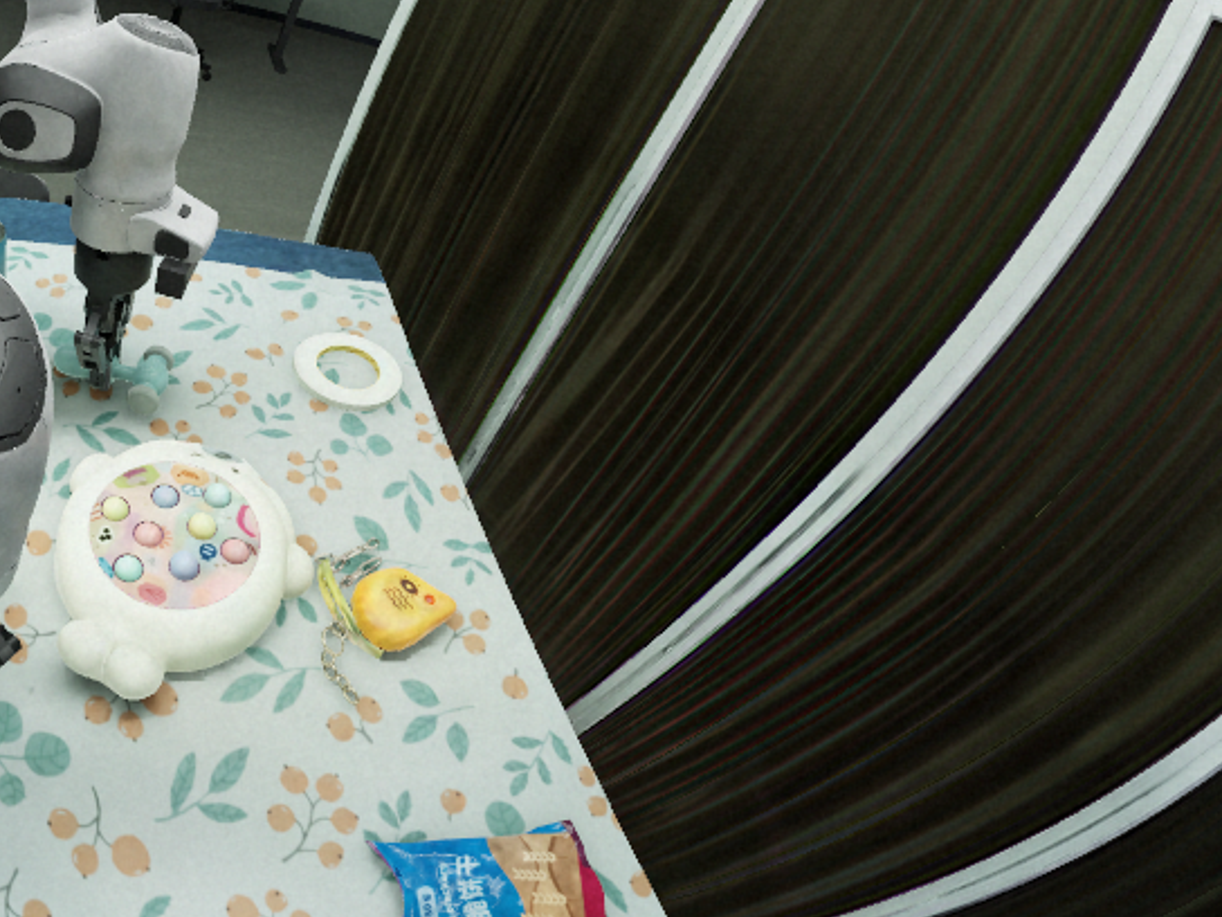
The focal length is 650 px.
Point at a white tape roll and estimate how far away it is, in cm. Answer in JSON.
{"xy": [389, 371], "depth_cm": 77.1}
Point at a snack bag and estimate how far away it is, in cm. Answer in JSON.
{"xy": [506, 900], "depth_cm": 34.4}
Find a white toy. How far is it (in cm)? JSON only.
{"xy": [133, 536], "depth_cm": 41.7}
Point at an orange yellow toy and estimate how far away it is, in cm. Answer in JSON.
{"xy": [382, 594], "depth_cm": 50.9}
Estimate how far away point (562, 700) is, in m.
1.24
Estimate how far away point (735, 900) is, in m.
0.66
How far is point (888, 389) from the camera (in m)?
0.76
